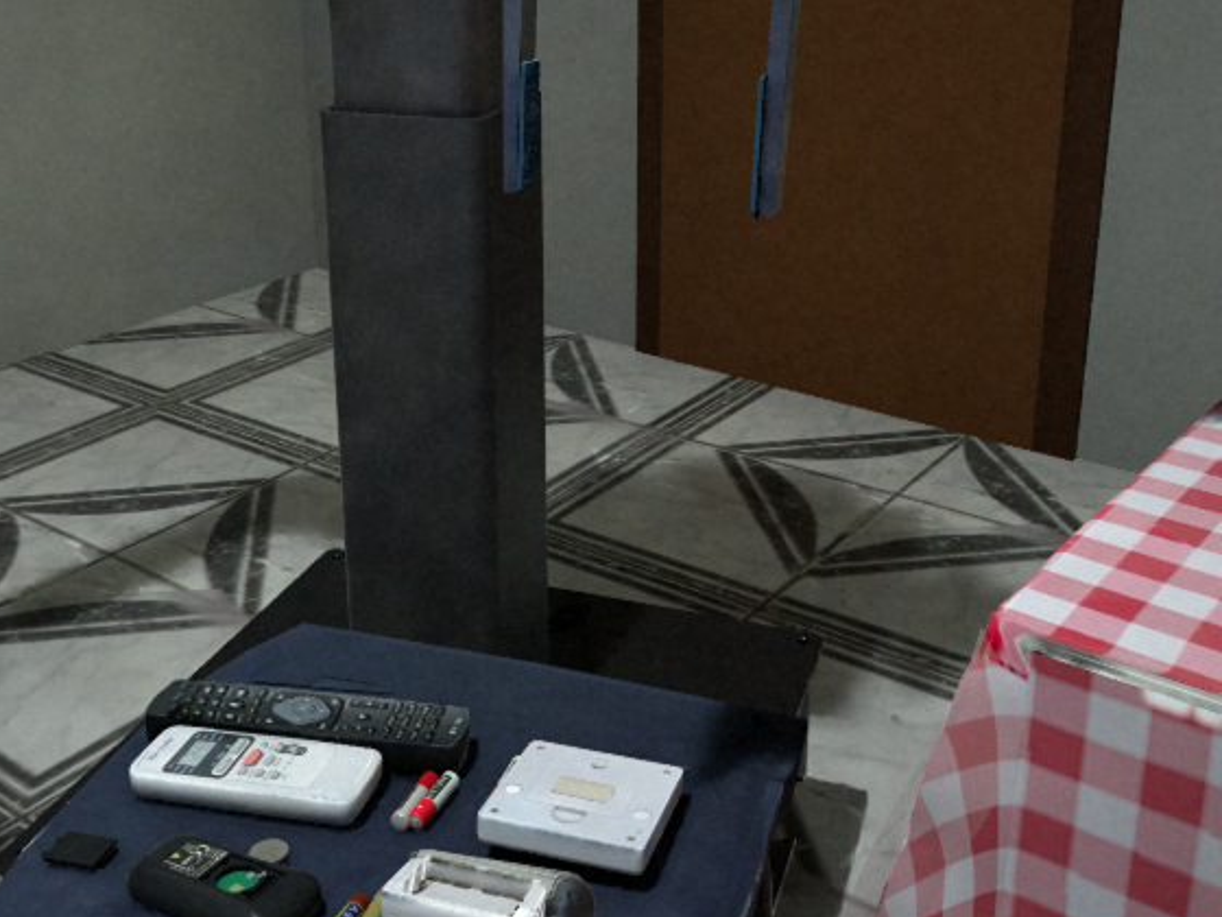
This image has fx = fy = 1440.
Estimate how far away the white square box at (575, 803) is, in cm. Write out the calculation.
Real size ~ 8.7 cm
Opposite edges: (497, 787), (667, 823)
Size in pixels = sqrt((667 - 497)**2 + (823 - 787)**2) = 174 px
Depth = focal length * real size / size in pixels = 1440 * 8.7 / 174 = 72.0 cm
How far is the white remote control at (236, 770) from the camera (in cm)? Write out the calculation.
Real size ~ 13.1 cm
Opposite edges: (139, 757), (374, 789)
Size in pixels = sqrt((374 - 139)**2 + (789 - 757)**2) = 237 px
Depth = focal length * real size / size in pixels = 1440 * 13.1 / 237 = 79.6 cm
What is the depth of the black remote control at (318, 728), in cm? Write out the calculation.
Real size ~ 18.9 cm
Opposite edges: (146, 709), (468, 745)
Size in pixels = sqrt((468 - 146)**2 + (745 - 709)**2) = 324 px
Depth = focal length * real size / size in pixels = 1440 * 18.9 / 324 = 84.0 cm
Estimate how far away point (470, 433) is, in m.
1.136
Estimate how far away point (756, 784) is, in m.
0.772
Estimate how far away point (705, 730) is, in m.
0.828
